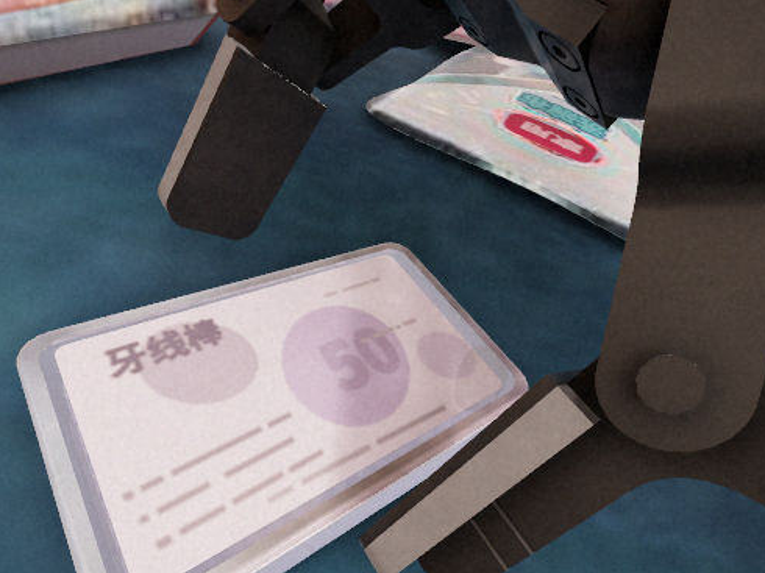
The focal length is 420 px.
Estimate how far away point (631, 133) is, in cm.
24.7
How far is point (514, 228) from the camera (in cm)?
18.5
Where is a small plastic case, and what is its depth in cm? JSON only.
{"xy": [178, 514], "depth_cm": 6.6}
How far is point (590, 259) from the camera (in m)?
0.185
